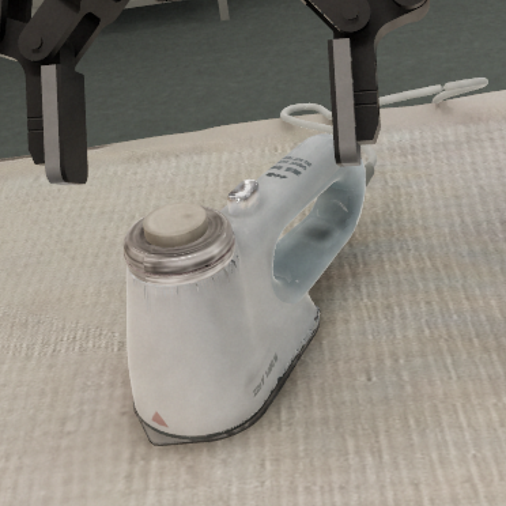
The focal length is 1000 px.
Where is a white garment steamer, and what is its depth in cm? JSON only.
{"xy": [203, 336], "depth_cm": 47.1}
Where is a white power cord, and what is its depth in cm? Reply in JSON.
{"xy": [430, 90], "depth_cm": 68.8}
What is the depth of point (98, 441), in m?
0.50
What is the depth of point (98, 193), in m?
0.74
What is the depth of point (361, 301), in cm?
57.8
